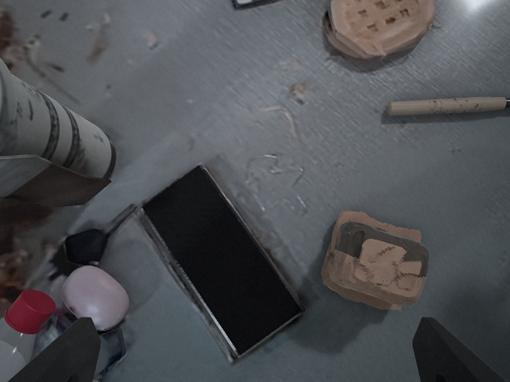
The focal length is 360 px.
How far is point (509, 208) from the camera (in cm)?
31.7
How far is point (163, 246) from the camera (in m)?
0.35
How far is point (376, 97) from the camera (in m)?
0.34
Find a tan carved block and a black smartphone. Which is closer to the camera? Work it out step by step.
Tan carved block: at (355, 250), depth ≈ 25.3 cm
Black smartphone: at (225, 253), depth ≈ 32.9 cm
Compare the depths: 25.3 < 32.9
Answer: tan carved block
